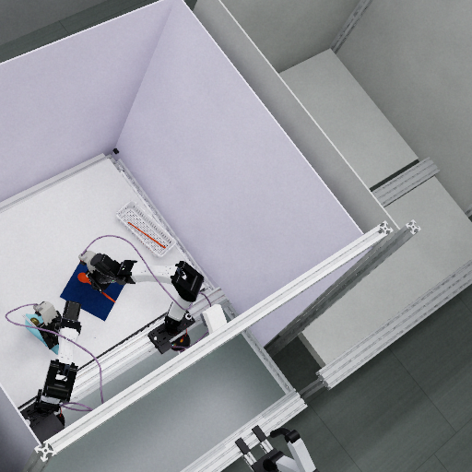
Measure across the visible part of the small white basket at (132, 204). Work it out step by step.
Actual size: about 26.5 cm
Opposite edges: (122, 207), (168, 251)
Apparent size = sqrt((168 - 122)^2 + (251 - 207)^2) = 64 px
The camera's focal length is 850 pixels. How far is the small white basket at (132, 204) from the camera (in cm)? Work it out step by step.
Distance from the camera = focal length * actual size / apparent size = 850 * 26.5 / 64 = 352.0 cm
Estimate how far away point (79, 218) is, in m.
3.454
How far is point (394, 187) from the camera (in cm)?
399.2
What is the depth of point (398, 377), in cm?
451.9
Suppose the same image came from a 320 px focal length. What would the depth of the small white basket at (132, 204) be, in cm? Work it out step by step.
Distance from the camera = focal length * actual size / apparent size = 320 * 26.5 / 64 = 132.5 cm
